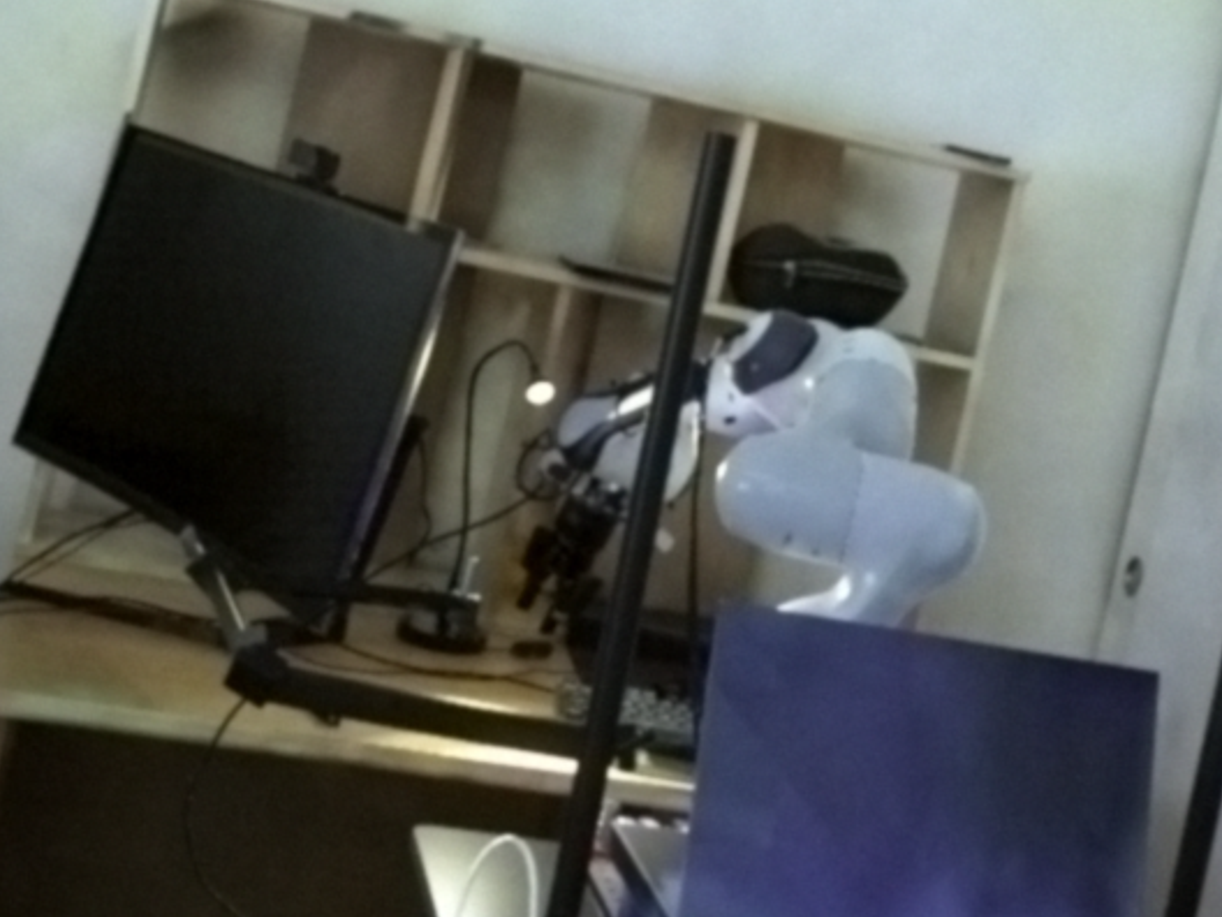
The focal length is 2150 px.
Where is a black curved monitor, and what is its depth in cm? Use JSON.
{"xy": [311, 334], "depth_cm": 237.4}
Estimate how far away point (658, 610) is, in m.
3.146
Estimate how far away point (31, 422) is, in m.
2.647
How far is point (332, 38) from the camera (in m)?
3.001
